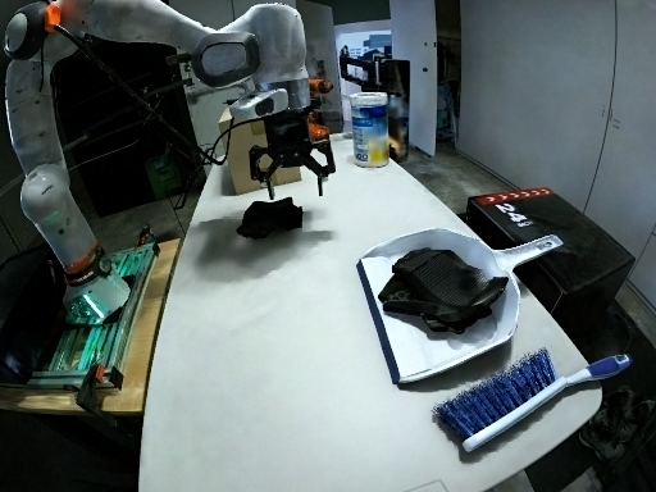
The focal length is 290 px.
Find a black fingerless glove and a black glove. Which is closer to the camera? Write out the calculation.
Black fingerless glove: pixel (460, 299), depth ≈ 36.5 cm
Black glove: pixel (277, 218), depth ≈ 60.0 cm
Comparison: 36.5 < 60.0
Answer: black fingerless glove
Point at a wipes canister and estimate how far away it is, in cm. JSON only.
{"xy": [369, 142], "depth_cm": 77.4}
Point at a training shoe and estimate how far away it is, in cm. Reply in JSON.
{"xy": [596, 434], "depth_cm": 66.7}
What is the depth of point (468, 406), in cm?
24.2
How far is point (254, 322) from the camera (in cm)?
41.1
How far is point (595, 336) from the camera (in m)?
1.069
